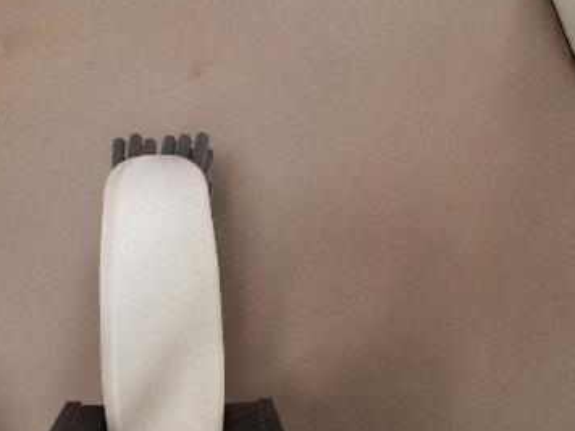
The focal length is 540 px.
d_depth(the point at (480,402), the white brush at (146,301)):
9 cm
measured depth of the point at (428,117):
25 cm
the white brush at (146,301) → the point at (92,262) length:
8 cm
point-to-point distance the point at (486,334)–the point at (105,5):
23 cm
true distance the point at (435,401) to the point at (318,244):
9 cm
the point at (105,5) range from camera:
23 cm
